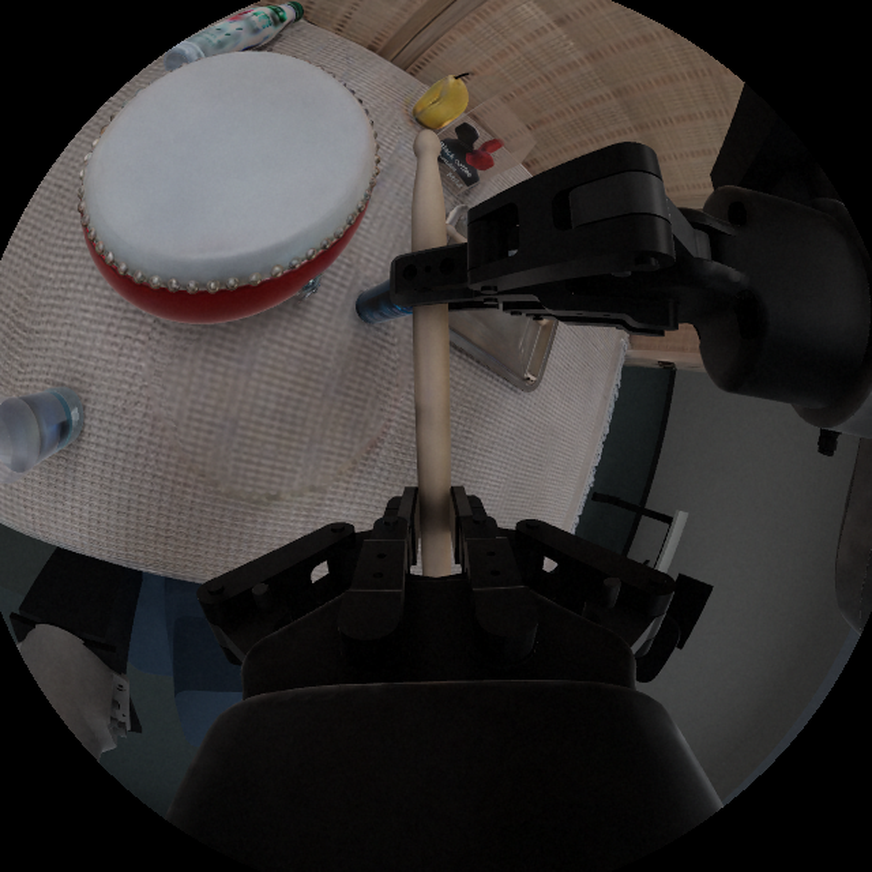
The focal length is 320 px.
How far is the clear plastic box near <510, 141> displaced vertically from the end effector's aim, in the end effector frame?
Up: 335 millimeters
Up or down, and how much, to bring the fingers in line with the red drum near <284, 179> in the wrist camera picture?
Up: 193 millimeters
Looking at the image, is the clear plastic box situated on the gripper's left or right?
Right
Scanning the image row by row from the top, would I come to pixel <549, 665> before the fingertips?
No
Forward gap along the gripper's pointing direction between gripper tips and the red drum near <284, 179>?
30 millimeters
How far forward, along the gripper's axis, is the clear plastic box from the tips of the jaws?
161 millimeters
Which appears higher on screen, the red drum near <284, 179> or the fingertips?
The red drum near <284, 179>
